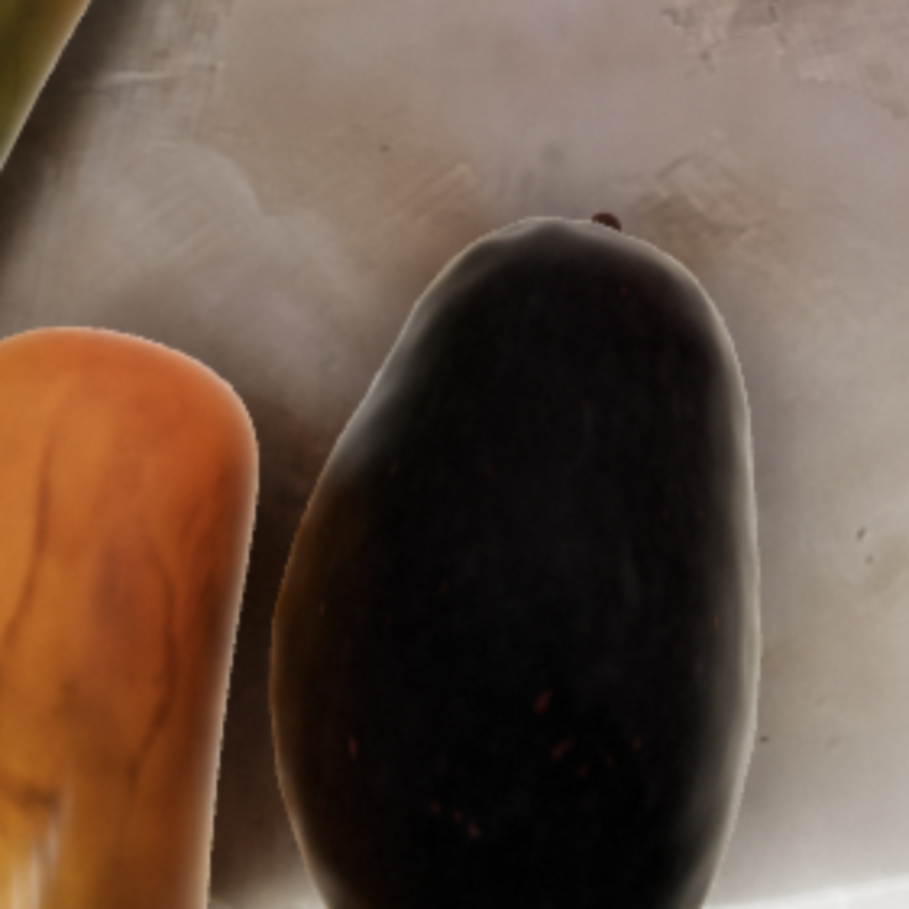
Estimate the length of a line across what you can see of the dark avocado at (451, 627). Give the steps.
Physical size ≈ 4.7 cm
Opposite edges: (271, 627), (760, 627)
Size in pixels = 760 − 271 = 489 px
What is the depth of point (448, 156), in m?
0.138
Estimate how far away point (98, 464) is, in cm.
9.3
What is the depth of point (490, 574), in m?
0.084
